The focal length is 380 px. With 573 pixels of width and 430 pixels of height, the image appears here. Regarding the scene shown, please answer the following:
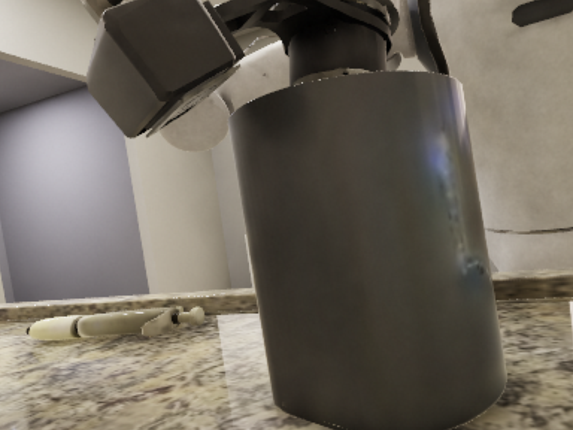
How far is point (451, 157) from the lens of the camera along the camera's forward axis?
6.48 inches

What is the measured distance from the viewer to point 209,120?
1.865 ft

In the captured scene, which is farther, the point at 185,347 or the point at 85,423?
the point at 185,347

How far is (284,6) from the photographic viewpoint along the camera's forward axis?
0.21m

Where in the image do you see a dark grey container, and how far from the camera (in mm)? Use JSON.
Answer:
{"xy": [411, 294], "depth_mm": 155}

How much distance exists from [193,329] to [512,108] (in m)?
0.46

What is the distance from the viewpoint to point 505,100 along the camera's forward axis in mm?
449

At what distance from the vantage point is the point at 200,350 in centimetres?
33.8

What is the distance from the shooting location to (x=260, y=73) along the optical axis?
0.57 m

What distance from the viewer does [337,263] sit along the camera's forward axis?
163mm

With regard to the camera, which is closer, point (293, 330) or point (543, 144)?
point (293, 330)

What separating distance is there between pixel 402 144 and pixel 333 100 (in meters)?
0.03

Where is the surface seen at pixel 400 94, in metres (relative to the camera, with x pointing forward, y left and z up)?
(0.158, -0.050, 0.051)

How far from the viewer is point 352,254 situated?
0.523 feet

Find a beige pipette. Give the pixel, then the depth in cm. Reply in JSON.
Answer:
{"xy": [132, 326], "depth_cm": 42.4}

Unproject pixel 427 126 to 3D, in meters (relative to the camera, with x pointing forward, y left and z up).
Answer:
(0.160, -0.063, 0.039)

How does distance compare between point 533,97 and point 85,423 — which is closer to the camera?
point 85,423

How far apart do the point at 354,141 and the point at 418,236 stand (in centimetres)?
4.9

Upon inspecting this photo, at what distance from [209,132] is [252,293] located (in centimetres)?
26.2
